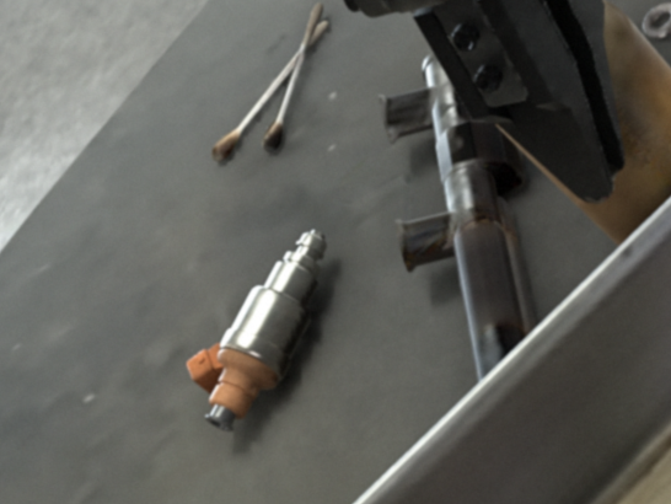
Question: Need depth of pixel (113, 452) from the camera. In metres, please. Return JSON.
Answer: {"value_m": 0.609}

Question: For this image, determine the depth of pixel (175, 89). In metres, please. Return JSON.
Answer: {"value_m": 0.727}

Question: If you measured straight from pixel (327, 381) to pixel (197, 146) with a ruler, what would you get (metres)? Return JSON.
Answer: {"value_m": 0.166}

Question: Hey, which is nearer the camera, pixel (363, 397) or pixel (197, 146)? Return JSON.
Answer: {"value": "pixel (363, 397)"}

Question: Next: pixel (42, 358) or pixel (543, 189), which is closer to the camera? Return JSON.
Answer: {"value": "pixel (543, 189)"}

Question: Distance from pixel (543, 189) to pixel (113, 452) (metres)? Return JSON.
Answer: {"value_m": 0.188}

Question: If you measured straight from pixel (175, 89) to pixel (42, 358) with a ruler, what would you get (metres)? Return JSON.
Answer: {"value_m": 0.135}

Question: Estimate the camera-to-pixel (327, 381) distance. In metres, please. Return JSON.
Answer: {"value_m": 0.561}

